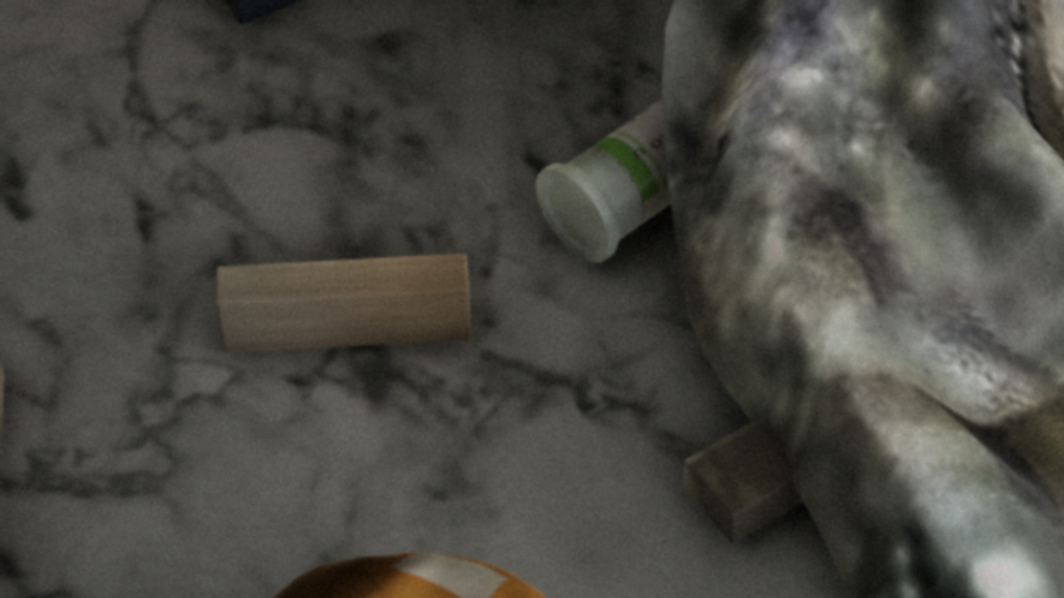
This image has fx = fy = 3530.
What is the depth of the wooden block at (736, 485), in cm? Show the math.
True span ≈ 3.0 cm
Endpoints: (699, 506), (787, 457)
Span in pixels = sqrt((787 - 699)^2 + (506 - 457)^2) = 101 px
Depth = focal length * true span / span in pixels = 3530 * 3.0 / 101 = 104.9 cm
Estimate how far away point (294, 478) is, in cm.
105.8
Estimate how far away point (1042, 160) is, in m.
1.052
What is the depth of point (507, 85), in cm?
115.3
